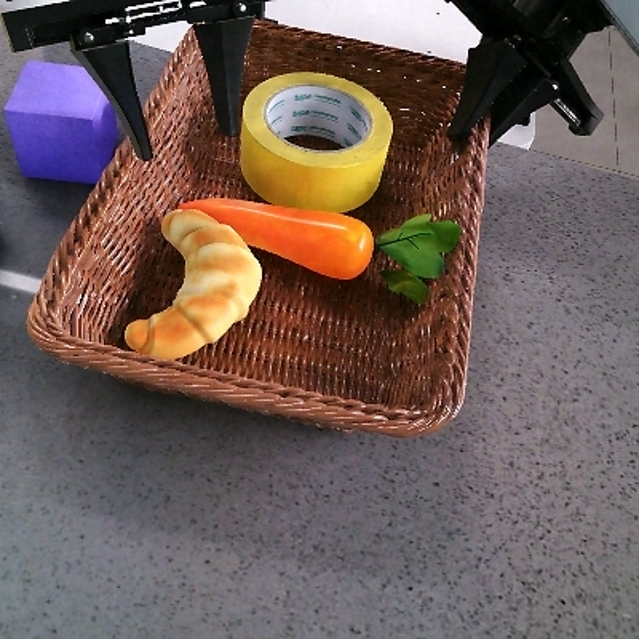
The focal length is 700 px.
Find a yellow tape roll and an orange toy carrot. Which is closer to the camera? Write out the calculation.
Yellow tape roll: at (299, 111), depth ≈ 54.4 cm
Orange toy carrot: at (419, 240), depth ≈ 44.5 cm
Depths: 44.5 < 54.4
Closer: orange toy carrot
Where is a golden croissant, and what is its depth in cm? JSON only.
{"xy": [214, 299], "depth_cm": 41.3}
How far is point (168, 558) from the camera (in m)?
0.367
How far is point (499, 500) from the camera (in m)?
0.410
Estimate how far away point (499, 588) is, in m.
0.379
